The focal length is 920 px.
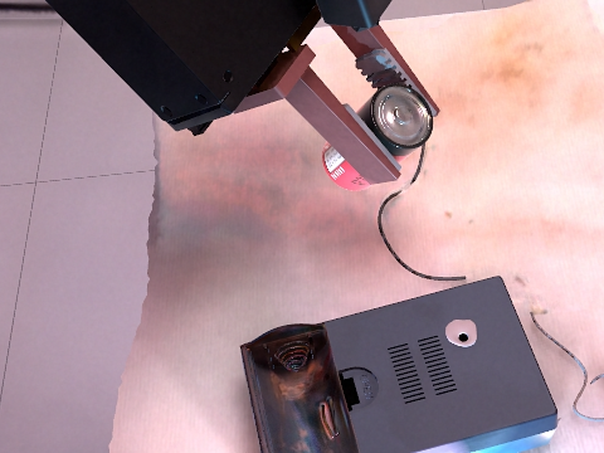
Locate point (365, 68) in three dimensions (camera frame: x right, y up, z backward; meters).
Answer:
(0.029, 0.072, -0.423)

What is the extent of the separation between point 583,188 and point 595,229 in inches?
1.08

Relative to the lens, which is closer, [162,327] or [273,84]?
[273,84]

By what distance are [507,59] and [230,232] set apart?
7.80 inches

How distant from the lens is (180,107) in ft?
1.18

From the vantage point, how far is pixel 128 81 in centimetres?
36.4

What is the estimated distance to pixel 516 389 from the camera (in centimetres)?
39.5

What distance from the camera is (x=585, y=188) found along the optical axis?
49.1 cm

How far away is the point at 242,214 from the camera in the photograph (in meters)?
0.51

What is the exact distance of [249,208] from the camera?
51.0 cm

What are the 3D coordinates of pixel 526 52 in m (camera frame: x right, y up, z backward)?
(0.135, 0.105, -0.552)

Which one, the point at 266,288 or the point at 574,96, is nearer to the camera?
the point at 266,288

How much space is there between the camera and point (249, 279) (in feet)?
1.58

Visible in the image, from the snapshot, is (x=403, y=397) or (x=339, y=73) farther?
(x=339, y=73)

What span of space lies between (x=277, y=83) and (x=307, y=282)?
14.4 cm

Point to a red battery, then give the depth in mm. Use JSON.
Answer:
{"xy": [402, 121], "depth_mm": 406}

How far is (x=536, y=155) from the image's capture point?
507mm

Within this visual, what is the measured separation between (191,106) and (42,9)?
1.54 meters
